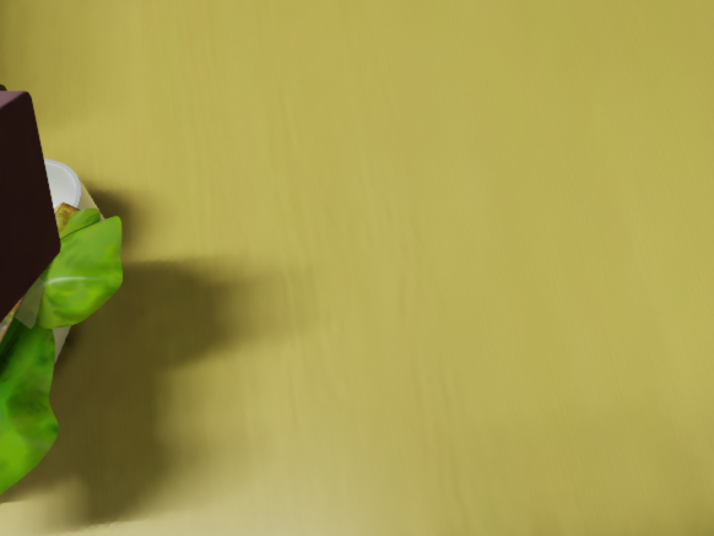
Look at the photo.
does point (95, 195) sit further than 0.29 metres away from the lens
yes
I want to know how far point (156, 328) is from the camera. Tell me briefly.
The distance between the lens and point (156, 328) is 0.418 metres.
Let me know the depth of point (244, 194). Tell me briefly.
Point (244, 194) sits 0.443 metres from the camera.
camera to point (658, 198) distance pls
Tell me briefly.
Looking through the camera, point (658, 198) is about 0.430 metres away.
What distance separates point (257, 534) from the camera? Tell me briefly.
The range from the camera to point (257, 534) is 0.379 metres.
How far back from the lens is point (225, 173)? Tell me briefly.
The picture puts point (225, 173) at a depth of 0.448 metres.
